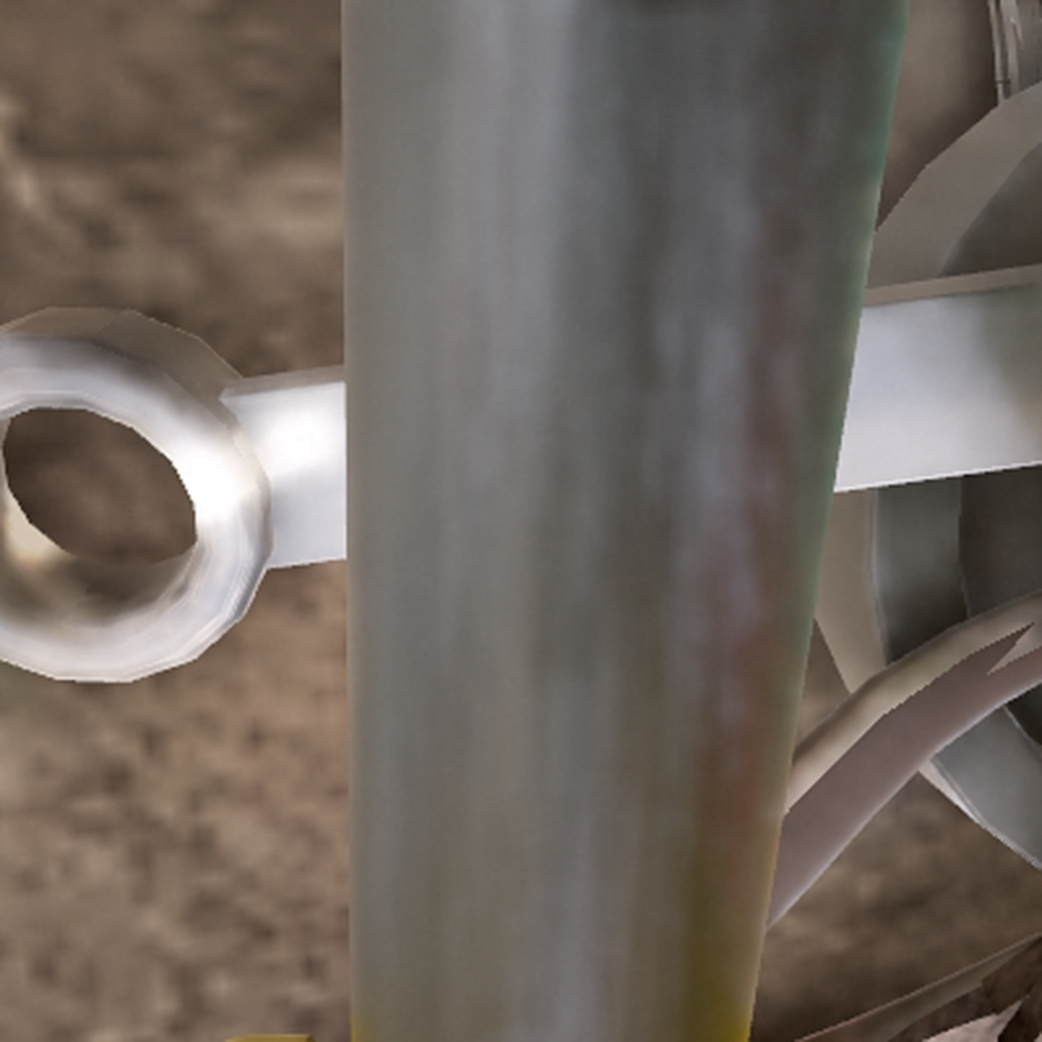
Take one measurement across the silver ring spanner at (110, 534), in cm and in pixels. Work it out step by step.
Actual size ≈ 4.3 cm
Edges: (110, 307), (110, 679)
Apparent size = 679 - 307 = 372 px
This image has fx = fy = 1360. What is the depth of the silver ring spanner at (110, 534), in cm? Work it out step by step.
Distance from the camera = focal length · actual size / apparent size = 1360 · 4.3 / 372 = 15.7 cm
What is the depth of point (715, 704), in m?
0.061
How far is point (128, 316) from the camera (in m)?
0.154
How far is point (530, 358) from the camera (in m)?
0.053
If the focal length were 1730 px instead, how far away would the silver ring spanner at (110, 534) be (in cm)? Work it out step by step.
Distance from the camera = focal length · actual size / apparent size = 1730 · 4.3 / 372 = 20.0 cm
